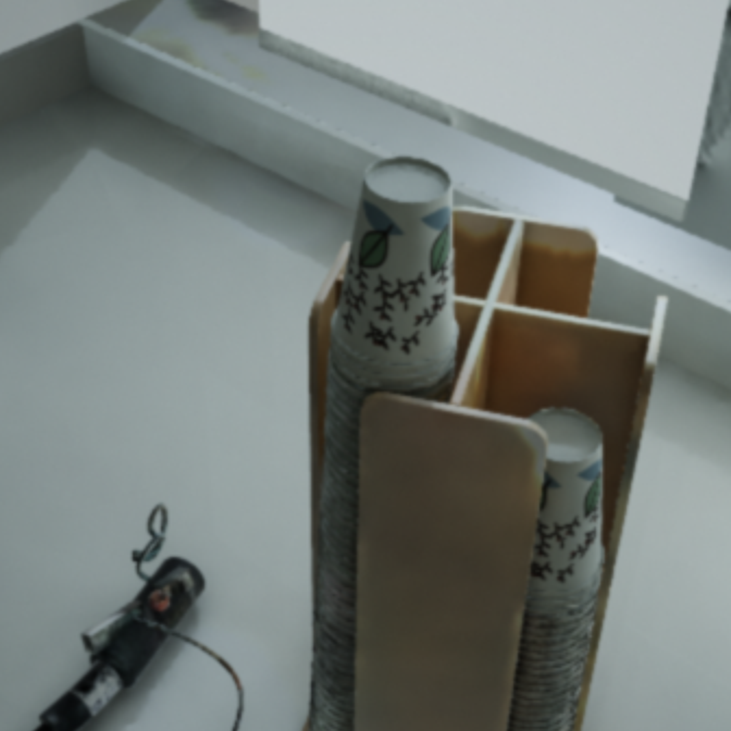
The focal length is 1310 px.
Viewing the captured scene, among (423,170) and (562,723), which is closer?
(423,170)

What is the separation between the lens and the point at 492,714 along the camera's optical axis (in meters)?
1.02

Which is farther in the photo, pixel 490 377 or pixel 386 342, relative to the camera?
pixel 490 377

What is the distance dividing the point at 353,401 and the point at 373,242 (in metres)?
0.12

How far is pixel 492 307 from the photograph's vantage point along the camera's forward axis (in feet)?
3.02

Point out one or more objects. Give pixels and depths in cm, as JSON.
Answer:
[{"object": "black gadget", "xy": [142, 638], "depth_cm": 121.7}]

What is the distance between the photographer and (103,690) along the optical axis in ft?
3.89

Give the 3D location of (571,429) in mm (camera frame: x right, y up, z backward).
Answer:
(141, -44, -899)

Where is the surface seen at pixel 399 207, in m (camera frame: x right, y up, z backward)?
(0.020, 0.095, -0.788)

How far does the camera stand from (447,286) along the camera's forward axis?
83.6cm

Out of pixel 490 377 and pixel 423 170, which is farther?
pixel 490 377

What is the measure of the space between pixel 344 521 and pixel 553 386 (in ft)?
0.59

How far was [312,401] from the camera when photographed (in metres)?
0.97

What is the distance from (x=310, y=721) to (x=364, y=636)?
0.19m

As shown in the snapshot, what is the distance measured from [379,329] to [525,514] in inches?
6.33

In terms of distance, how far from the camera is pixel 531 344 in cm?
93.1

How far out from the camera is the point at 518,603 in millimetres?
929

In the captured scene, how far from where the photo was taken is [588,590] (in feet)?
3.09
